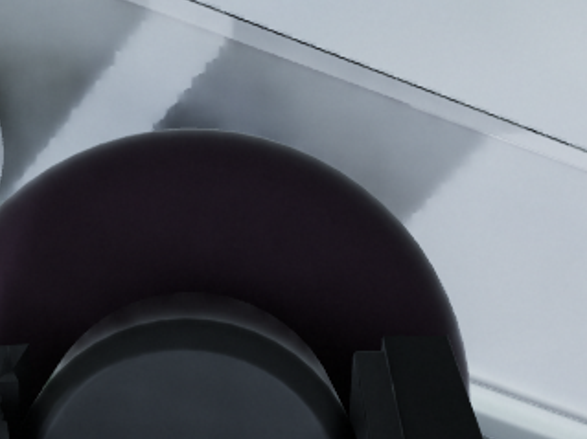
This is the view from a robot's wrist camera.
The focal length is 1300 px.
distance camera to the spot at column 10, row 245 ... 0.150 m.
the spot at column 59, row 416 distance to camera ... 0.118 m.
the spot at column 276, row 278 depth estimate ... 0.147 m.
